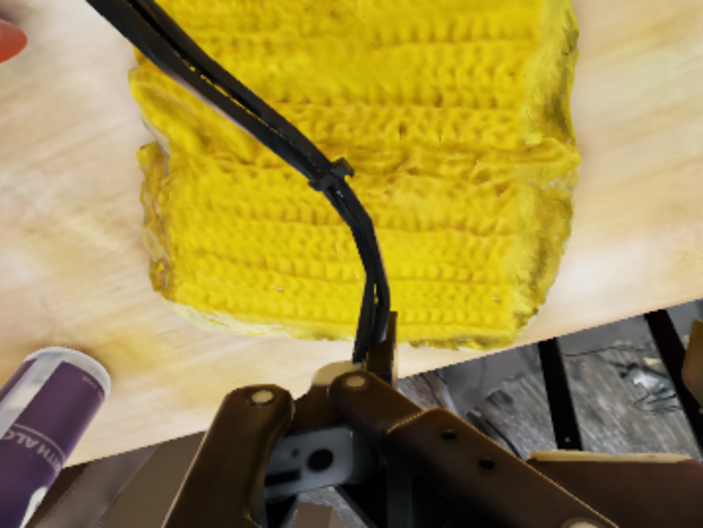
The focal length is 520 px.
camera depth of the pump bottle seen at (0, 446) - 26.4 cm.
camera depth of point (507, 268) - 22.8 cm.
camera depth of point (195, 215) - 23.6 cm.
